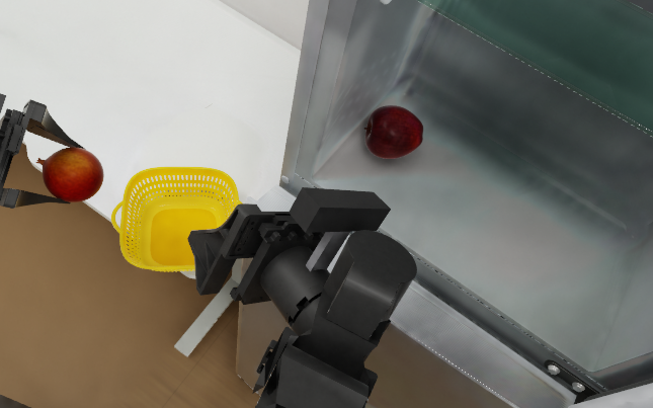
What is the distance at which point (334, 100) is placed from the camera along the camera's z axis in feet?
1.73

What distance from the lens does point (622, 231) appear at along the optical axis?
682 mm

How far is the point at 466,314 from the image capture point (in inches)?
25.25

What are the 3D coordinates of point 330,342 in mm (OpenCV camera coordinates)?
(3, 103, 366)

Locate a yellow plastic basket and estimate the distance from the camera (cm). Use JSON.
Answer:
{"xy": [154, 244], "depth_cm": 89.5}

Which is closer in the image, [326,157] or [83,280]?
[326,157]

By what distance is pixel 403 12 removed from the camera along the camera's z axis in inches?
21.61

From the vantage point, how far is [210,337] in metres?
1.59

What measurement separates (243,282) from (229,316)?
1248 millimetres

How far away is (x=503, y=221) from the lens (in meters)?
0.66

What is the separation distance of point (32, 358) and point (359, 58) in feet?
4.74

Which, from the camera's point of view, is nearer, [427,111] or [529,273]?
[529,273]

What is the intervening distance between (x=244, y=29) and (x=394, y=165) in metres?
0.71

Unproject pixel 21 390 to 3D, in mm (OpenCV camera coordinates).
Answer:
(-883, 539, 1409)

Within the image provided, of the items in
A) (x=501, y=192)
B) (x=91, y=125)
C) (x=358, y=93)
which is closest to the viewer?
(x=358, y=93)

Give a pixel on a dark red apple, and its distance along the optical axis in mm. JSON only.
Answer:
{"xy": [383, 140], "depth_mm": 636}

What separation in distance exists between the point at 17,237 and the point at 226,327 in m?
0.76

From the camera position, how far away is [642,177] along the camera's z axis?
62.5cm

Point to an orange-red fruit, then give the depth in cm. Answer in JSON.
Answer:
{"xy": [84, 169], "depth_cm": 61.4}

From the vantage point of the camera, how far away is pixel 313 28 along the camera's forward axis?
0.46 m
